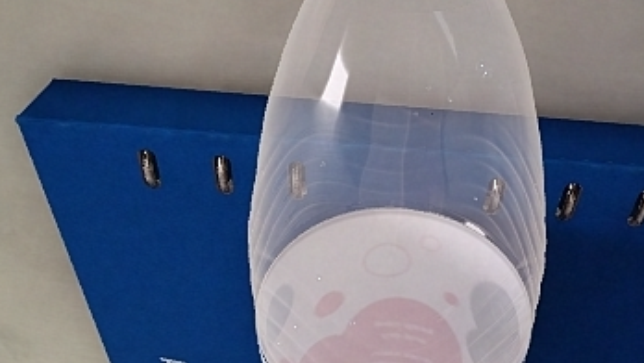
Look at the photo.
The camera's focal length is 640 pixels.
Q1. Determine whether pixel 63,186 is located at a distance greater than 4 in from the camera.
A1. Yes

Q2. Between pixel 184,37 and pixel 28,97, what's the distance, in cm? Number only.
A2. 5.1

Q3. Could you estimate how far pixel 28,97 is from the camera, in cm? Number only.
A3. 18.5

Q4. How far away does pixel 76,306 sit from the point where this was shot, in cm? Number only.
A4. 23.7

